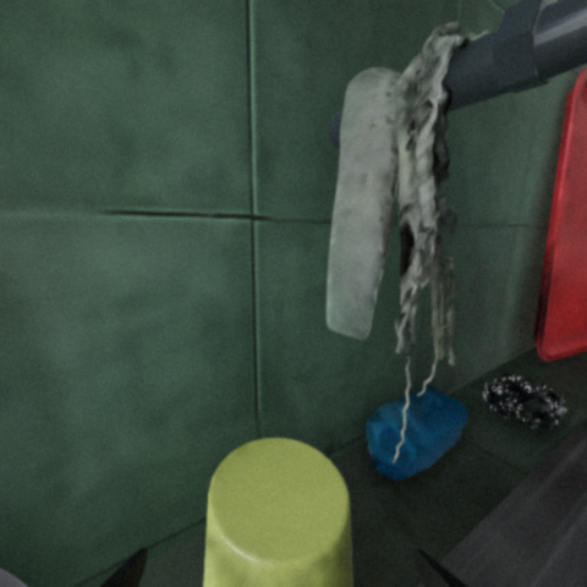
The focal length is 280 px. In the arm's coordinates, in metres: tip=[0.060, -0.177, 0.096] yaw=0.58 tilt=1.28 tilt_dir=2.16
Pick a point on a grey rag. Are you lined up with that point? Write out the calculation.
Grey rag: at (394, 138)
Where the gripper would land if lowered vertically: below the image
Gap right in the image: about 0.063 m
Gap up in the image: about 0.063 m
Image right, in the arm's axes = (cos(yaw), sin(yaw)) = (cos(0.58), sin(0.58)) = (0.836, 0.548)
Image up, in the arm's axes = (-sin(yaw), cos(yaw)) = (-0.548, 0.836)
Move = gap right * image right + gap up * image up = 0.063 * (0.836, 0.548) + 0.063 * (-0.548, 0.836) = (0.018, 0.087) m
Target = tip + move = (0.060, -0.177) + (0.018, 0.087) = (0.078, -0.090) m
Distance to move = sqrt(0.018^2 + 0.087^2) = 0.089 m
Lined up (within 0.02 m)? 0.089 >= 0.02, so no
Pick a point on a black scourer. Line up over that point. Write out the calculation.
Black scourer: at (505, 394)
Where the gripper would land if lowered vertically: below the image
Gap right in the image: about 0.258 m
Gap up in the image: about 0.180 m
Image right, in the arm's axes = (cos(yaw), sin(yaw)) = (cos(0.58), sin(0.58)) = (0.836, 0.548)
Image up, in the arm's axes = (-sin(yaw), cos(yaw)) = (-0.548, 0.836)
Move = gap right * image right + gap up * image up = 0.258 * (0.836, 0.548) + 0.180 * (-0.548, 0.836) = (0.117, 0.292) m
Target = tip + move = (0.060, -0.177) + (0.117, 0.292) = (0.177, 0.115) m
Distance to move = sqrt(0.117^2 + 0.292^2) = 0.315 m
Lined up before moving (within 0.02 m)? 0.315 >= 0.02, so no
